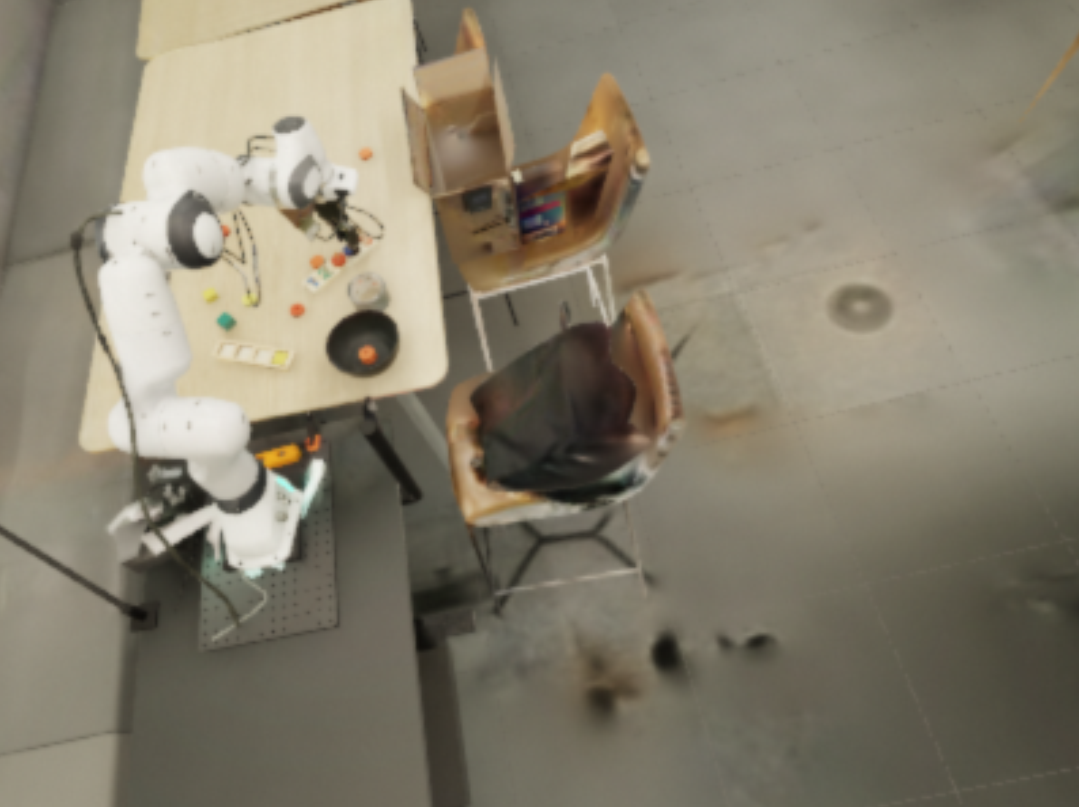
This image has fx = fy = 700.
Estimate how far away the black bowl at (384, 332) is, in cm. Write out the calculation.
Actual span ~ 16.4 cm
Edges: (326, 343), (398, 343)
Span in pixels = 398 - 326 = 72 px
Distance = focal length * actual span / span in pixels = 700 * 16.4 / 72 = 159.4 cm
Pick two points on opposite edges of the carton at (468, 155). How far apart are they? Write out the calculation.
Actual span ~ 26.7 cm
Edges: (410, 165), (513, 148)
Span in pixels = sqrt((513 - 410)**2 + (165 - 148)**2) = 104 px
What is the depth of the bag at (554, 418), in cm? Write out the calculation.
Actual span ~ 34.7 cm
Edges: (534, 345), (574, 486)
Span in pixels = sqrt((574 - 534)**2 + (486 - 345)**2) = 147 px
Distance = focal length * actual span / span in pixels = 700 * 34.7 / 147 = 165.2 cm
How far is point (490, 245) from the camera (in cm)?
199.3
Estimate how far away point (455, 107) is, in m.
1.968
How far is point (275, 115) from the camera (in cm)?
207.0
